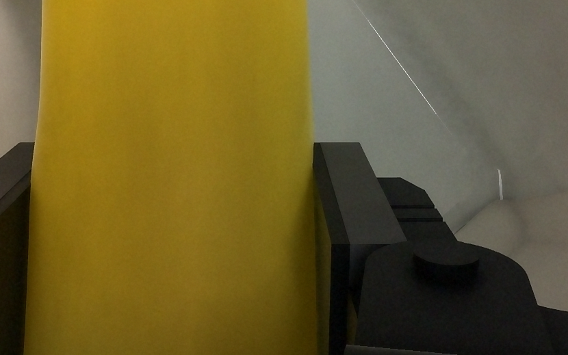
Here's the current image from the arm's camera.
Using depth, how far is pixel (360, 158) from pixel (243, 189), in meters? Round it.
About 0.02 meters
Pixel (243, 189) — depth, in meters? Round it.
About 0.07 meters
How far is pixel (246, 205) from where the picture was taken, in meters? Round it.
About 0.07 meters
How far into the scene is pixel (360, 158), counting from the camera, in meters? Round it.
About 0.09 meters
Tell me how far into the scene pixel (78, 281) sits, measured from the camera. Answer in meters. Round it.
About 0.07 meters
